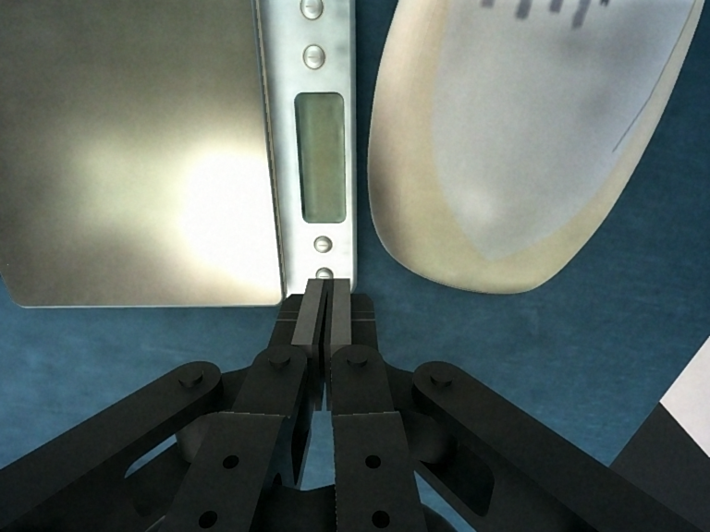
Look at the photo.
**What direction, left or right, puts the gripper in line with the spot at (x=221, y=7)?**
left

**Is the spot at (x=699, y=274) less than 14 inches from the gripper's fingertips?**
yes

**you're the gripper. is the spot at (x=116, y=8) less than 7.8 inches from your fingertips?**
yes

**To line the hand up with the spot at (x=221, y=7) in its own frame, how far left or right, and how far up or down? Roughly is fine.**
left 1 inch / up 3 inches

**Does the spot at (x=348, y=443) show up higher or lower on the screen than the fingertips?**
lower

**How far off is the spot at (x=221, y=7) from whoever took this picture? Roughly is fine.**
4 inches

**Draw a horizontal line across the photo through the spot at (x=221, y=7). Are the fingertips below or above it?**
below

